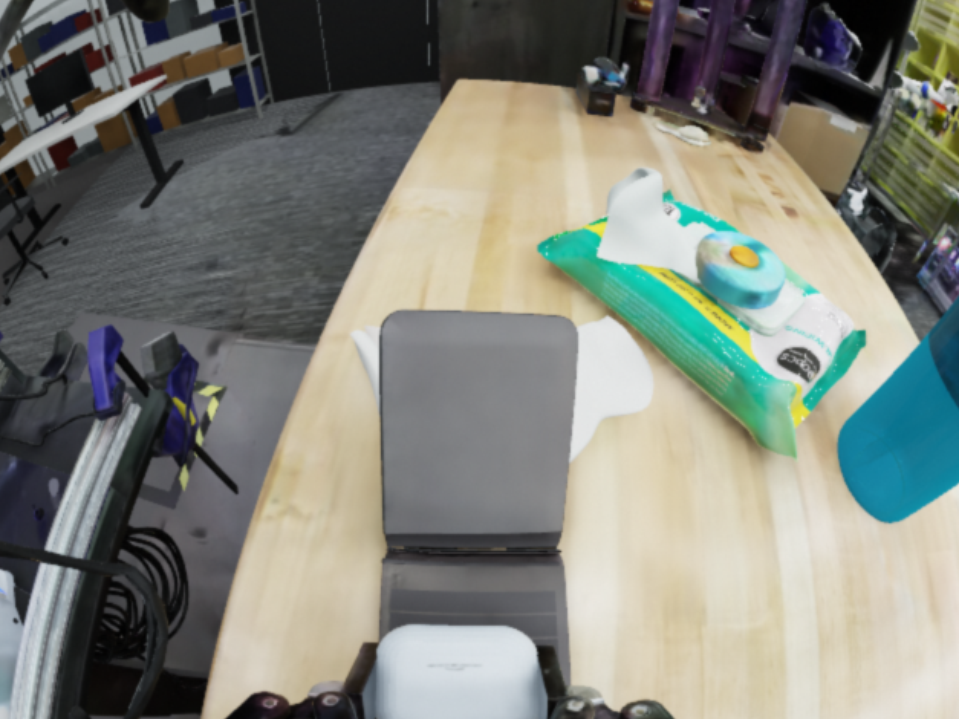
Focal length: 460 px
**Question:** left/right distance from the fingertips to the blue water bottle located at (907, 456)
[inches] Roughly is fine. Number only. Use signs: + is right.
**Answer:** 11

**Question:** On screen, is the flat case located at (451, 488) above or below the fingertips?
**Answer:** above

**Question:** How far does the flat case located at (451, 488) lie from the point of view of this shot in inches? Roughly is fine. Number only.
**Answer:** 9

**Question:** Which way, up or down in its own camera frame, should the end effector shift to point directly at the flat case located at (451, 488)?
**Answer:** up

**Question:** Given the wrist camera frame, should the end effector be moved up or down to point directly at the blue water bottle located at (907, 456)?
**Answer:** up

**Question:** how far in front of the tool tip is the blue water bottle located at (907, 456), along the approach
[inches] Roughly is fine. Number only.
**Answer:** 1

